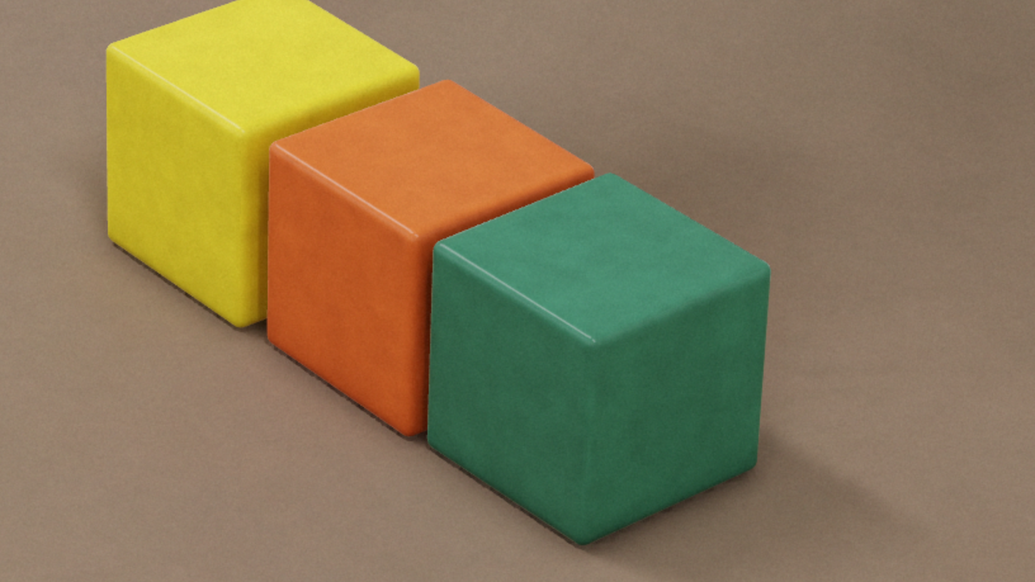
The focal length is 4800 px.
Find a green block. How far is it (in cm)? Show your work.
Pixel: (623, 351)
Edge pixels: (430, 353), (764, 364)
Size in pixels = √((764 − 430)² + (364 − 353)²) = 334 px
Physical size ≈ 6.8 cm
Distance from the camera = focal length × physical size ÷ size in pixels = 4800 × 6.8 ÷ 334 = 97.7 cm
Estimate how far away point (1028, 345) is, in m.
1.041
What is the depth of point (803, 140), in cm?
111.7
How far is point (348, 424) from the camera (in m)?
1.007
